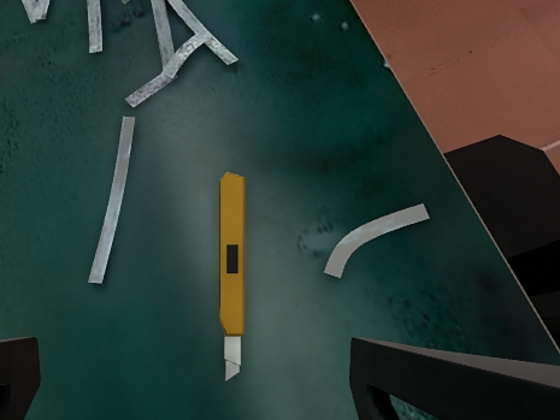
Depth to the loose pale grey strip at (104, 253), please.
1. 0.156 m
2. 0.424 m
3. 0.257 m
3. 0.257 m
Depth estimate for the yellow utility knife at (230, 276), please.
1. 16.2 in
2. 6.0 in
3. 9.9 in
3. 9.9 in
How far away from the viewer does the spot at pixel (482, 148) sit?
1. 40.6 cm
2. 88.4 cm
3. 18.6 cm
2. 88.4 cm
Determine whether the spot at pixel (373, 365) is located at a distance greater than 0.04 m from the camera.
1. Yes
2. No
1. Yes
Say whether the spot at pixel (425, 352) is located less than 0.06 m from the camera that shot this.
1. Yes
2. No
2. No
